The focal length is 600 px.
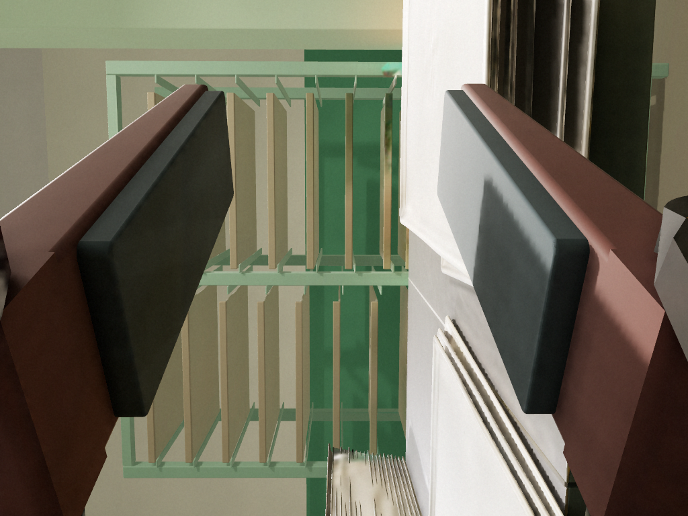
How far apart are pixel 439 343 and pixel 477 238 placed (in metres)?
0.67

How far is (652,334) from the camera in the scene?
0.04 meters

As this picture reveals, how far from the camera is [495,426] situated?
504 mm

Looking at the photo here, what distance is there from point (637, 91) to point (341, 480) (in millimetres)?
983

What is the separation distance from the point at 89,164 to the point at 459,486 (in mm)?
637

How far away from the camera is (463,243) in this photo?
0.291ft

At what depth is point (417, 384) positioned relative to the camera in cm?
112.5

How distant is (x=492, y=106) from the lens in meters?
0.09

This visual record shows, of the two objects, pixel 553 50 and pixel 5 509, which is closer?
pixel 5 509

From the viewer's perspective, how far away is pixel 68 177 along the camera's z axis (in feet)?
0.21

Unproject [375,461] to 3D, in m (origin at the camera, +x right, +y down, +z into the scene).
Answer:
(0.068, 0.433, 1.277)

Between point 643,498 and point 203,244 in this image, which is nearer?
point 643,498

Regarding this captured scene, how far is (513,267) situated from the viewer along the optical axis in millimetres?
63

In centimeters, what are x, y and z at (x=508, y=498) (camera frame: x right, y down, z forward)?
(12.3, 18.0, 45.1)

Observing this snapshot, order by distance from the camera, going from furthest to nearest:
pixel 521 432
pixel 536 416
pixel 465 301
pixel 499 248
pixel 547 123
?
pixel 465 301, pixel 521 432, pixel 536 416, pixel 547 123, pixel 499 248

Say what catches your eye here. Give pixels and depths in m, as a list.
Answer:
- silver baking tray (485,473): 0.520 m

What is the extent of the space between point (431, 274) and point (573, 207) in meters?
0.91

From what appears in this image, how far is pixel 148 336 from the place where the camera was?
0.06 metres
